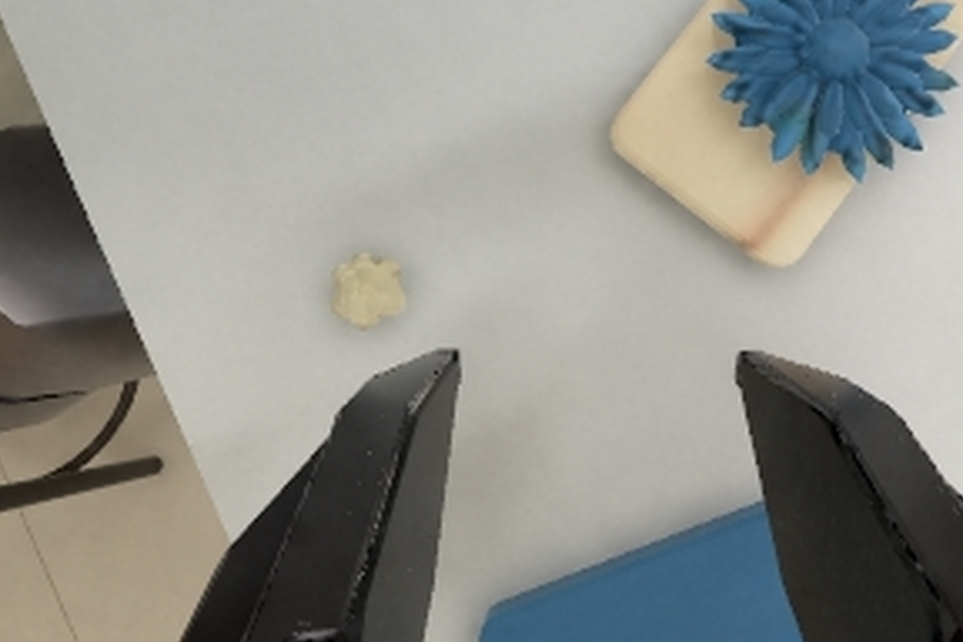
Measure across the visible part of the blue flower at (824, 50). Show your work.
Physical span: about 5.3 cm
Endpoints: (739, 2), (939, 116)
Span in the image = sqrt((939 - 739)^2 + (116 - 2)^2) = 230 px
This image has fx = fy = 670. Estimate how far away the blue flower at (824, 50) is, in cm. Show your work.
Distance from the camera = focal length * physical span / span in the image = 670 * 5.3 / 230 = 15.4 cm
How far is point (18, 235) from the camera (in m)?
0.20
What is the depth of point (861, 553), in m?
0.06
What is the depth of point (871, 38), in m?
0.15
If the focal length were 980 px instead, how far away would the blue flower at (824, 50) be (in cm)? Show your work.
Distance from the camera = focal length * physical span / span in the image = 980 * 5.3 / 230 = 22.6 cm
